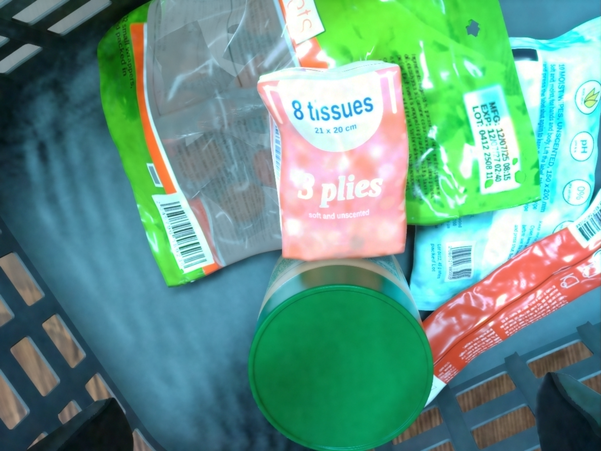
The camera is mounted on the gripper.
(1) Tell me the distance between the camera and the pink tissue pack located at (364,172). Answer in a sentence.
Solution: Measured from the camera, the pink tissue pack located at (364,172) is 19.3 cm away.
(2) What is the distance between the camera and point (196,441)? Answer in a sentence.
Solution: Point (196,441) sits 29.3 cm from the camera.
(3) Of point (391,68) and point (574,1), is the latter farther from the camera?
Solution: yes
